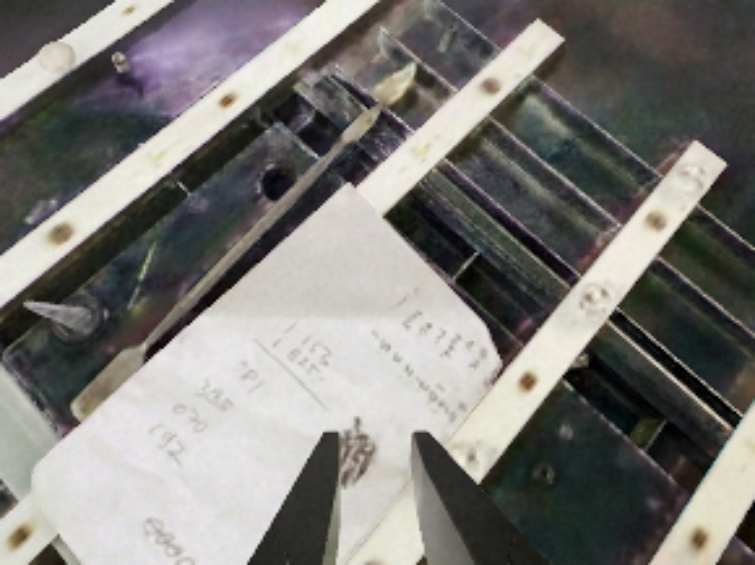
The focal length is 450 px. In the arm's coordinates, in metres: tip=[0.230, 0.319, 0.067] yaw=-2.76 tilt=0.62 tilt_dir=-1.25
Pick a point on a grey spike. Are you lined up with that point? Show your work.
Grey spike: at (79, 326)
Going straight down, the gripper lands at: (358, 429)
Offset right in the picture ≈ -0.102 m
Offset up in the picture ≈ 0.035 m
Picture right, in the arm's axes = (cos(yaw), sin(yaw)) = (cos(-2.76), sin(-2.76)) = (-0.928, -0.372)
Picture up, in the arm's axes = (-sin(yaw), cos(yaw)) = (0.372, -0.928)
Move = offset right × picture right + offset up × picture up = -0.102 × (-0.928, -0.372) + 0.035 × (0.372, -0.928) = (0.108, 0.005) m
Target = tip + move = (0.230, 0.319) + (0.108, 0.005) = (0.338, 0.324) m
Length of the move = √(0.108² + 0.005²) = 0.108 m
Lined up (within 0.02 m)? 0.108 ≥ 0.02, so no
